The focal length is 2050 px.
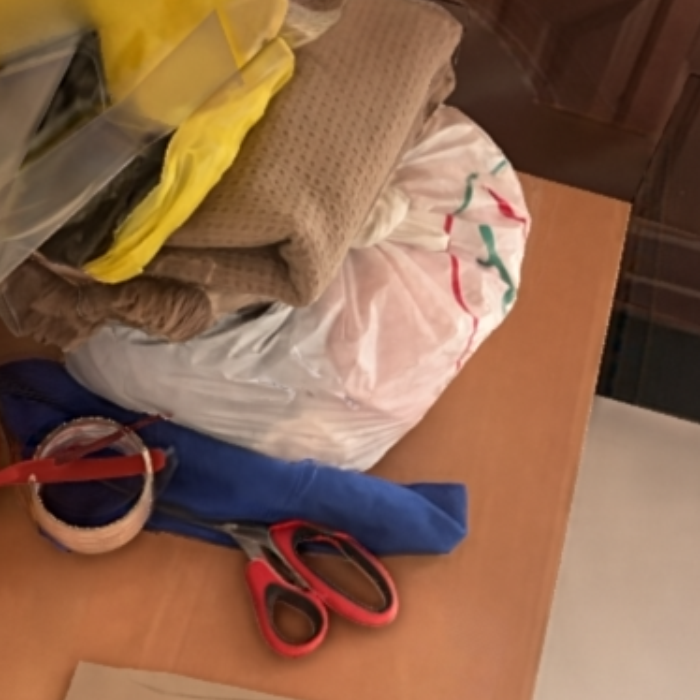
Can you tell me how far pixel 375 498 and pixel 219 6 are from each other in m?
0.352

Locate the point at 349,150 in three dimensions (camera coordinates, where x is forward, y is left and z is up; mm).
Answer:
(1341, 1, 131)

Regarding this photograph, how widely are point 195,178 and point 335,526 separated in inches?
11.51

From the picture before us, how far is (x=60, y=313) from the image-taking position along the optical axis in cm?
135.7

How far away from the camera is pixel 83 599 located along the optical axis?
1.389m

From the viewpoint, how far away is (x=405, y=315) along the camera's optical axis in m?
1.390

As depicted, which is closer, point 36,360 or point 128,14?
point 128,14

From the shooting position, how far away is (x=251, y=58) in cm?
134.1

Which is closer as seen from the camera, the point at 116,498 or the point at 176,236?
the point at 176,236

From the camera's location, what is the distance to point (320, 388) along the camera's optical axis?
4.497 ft

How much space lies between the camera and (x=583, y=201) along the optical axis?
1.630 metres

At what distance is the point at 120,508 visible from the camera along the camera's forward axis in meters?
1.416

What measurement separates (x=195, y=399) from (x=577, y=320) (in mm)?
340

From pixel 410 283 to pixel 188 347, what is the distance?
0.162 m

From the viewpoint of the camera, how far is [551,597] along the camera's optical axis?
56.79 inches

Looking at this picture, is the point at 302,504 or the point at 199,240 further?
the point at 302,504

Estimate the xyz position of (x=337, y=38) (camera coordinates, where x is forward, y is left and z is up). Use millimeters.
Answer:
(1394, 8, 212)

